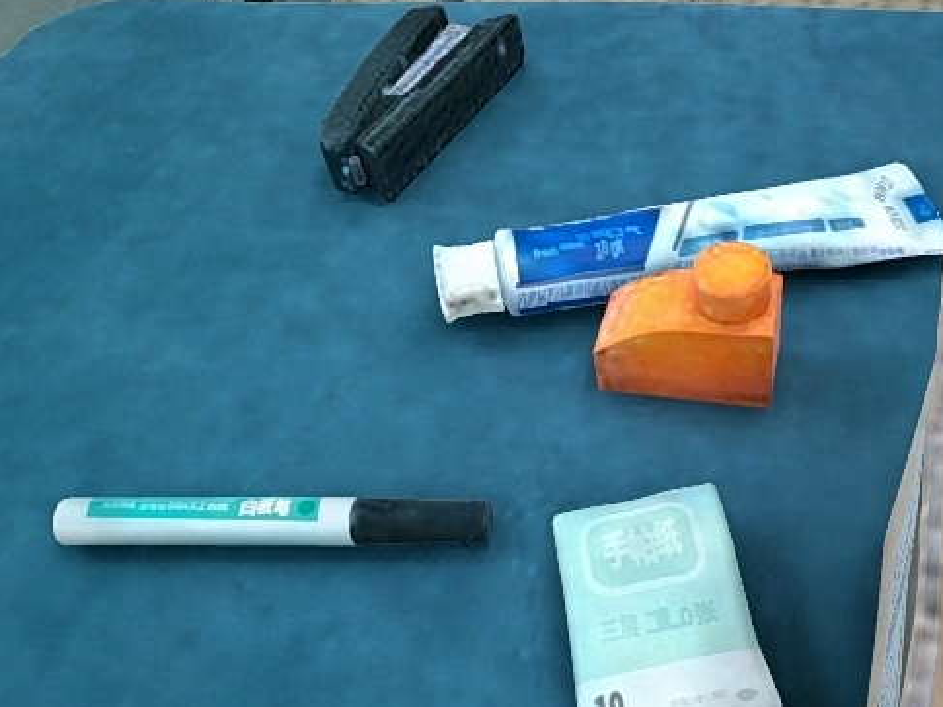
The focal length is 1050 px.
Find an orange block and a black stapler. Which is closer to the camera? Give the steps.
Orange block: at (731, 285), depth ≈ 33.9 cm
Black stapler: at (394, 90), depth ≈ 48.3 cm
Comparison: 33.9 < 48.3
Closer: orange block
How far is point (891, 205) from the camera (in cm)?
42.2
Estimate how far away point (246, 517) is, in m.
0.34
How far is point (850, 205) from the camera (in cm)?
41.8
